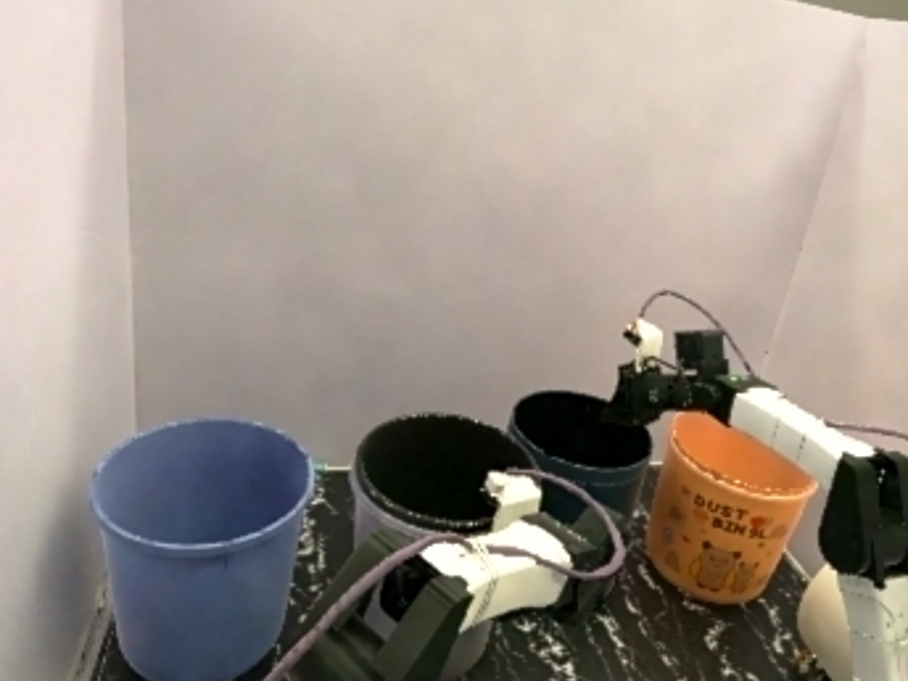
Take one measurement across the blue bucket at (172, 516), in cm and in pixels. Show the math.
Real span ≈ 22.7 cm
Opposite edges: (100, 529), (292, 572)
Apparent span = √((292 - 100)² + (572 - 529)²) = 197 px
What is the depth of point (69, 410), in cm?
90.4
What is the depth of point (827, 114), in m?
1.320
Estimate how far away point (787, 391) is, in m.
1.419
